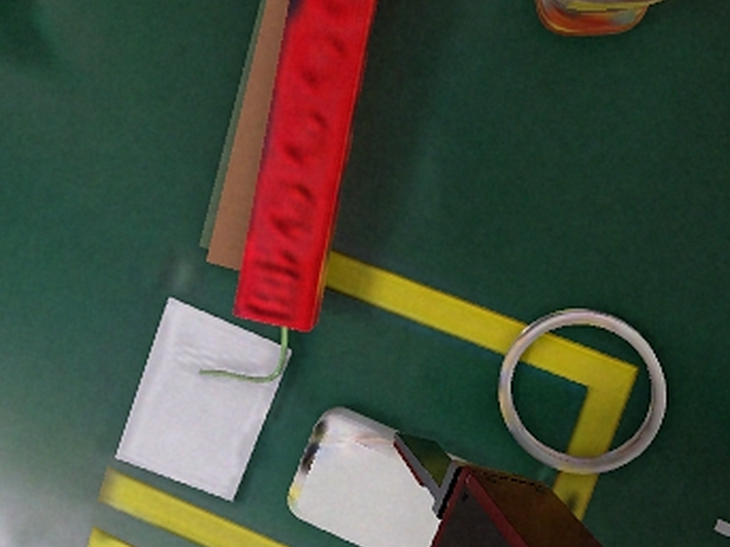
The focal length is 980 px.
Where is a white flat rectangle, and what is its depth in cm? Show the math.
Position in the image: (164, 411)
Edge pixels: (170, 476), (231, 323)
Span in the image = √((231 − 170)² + (476 − 323)²) = 165 px
True span ≈ 10.2 cm
Distance from the camera = focal length × true span / span in the image = 980 × 10.2 / 165 = 60.6 cm
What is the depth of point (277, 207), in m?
0.526
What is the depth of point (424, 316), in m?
0.564
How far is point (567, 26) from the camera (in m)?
0.501
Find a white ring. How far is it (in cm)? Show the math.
Position in the image: (605, 322)
Edge pixels: (522, 332), (641, 451)
Span in the image = √((641 − 522)² + (451 − 332)²) = 168 px
True span ≈ 9.1 cm
Distance from the camera = focal length × true span / span in the image = 980 × 9.1 / 168 = 53.1 cm
